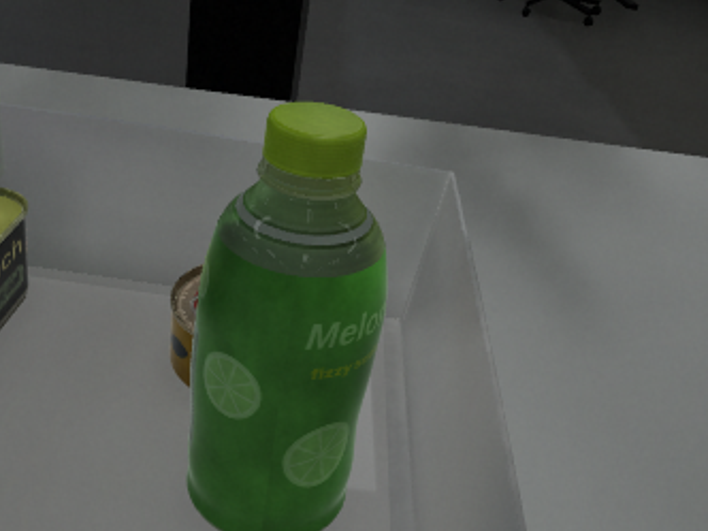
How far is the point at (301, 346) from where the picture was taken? Approximately 0.246m.
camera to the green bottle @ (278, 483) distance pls Approximately 0.275m.
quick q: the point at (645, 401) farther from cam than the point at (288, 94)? No.
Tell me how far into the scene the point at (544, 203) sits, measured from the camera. Approximately 0.605m.
